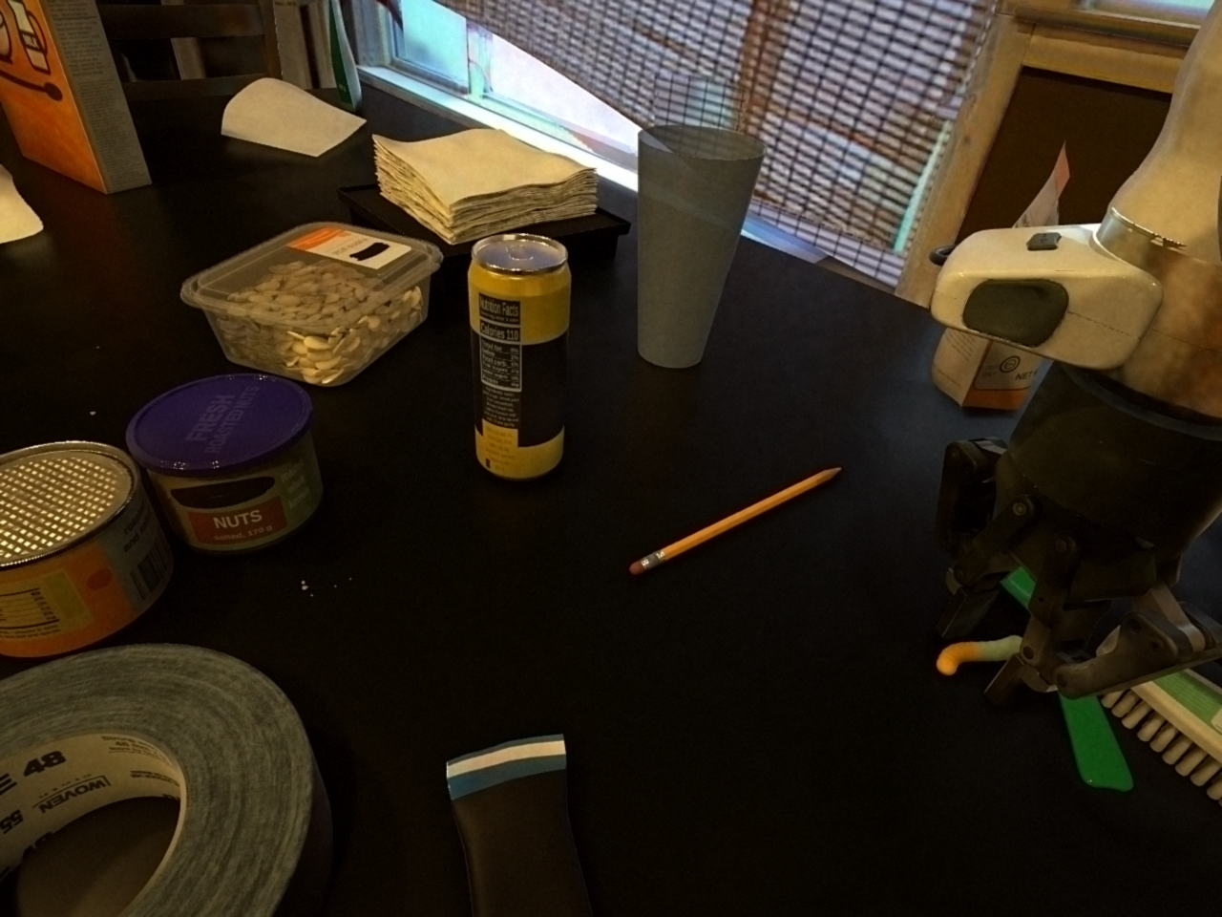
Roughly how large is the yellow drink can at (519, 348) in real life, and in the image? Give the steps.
Actual span ~ 15.0 cm
Opposite edges: (519, 233), (519, 481)
Span in the image = 481 - 233 = 248 px
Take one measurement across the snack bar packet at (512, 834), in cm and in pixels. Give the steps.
Actual span ~ 4.1 cm
Opposite edges: (462, 843), (569, 825)
Span in the image = sqrt((569 - 462)**2 + (843 - 825)**2) = 109 px
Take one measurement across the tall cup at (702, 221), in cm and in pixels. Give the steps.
Actual span ~ 17.7 cm
Opposite edges: (702, 126), (702, 356)
Span in the image = 356 - 126 = 230 px
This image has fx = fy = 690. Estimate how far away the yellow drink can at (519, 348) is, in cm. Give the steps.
Depth = focal length * actual span / span in the image = 690 * 15.0 / 248 = 41.7 cm
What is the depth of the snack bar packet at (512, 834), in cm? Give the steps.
Depth = focal length * actual span / span in the image = 690 * 4.1 / 109 = 26.0 cm
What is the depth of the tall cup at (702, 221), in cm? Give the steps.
Depth = focal length * actual span / span in the image = 690 * 17.7 / 230 = 53.1 cm
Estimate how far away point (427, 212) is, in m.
0.679
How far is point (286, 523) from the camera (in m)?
0.390
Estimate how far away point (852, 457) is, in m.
0.505
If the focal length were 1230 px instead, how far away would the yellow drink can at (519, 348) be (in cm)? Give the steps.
Depth = focal length * actual span / span in the image = 1230 * 15.0 / 248 = 74.4 cm
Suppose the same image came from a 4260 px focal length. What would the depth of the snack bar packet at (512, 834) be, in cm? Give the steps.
Depth = focal length * actual span / span in the image = 4260 * 4.1 / 109 = 160.2 cm
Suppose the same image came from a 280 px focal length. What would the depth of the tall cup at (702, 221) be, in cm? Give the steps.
Depth = focal length * actual span / span in the image = 280 * 17.7 / 230 = 21.5 cm
